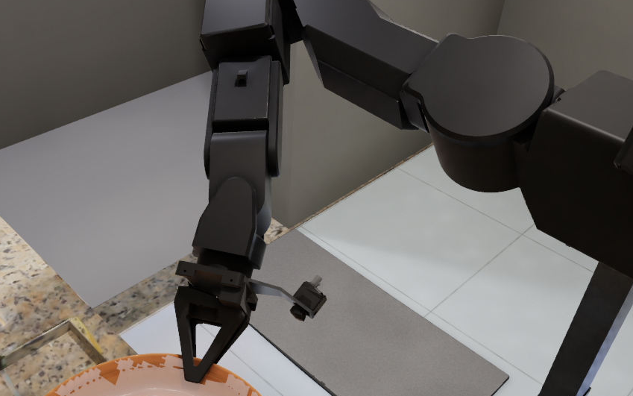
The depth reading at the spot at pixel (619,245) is 56 cm.
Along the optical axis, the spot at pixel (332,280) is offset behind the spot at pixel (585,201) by 181 cm.
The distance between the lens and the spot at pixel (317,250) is 250 cm.
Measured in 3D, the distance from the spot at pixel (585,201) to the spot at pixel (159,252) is 206 cm.
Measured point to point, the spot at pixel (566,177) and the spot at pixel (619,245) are 7 cm apart.
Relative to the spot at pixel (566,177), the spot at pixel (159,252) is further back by 188 cm.
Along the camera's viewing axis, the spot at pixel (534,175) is 59 cm out.
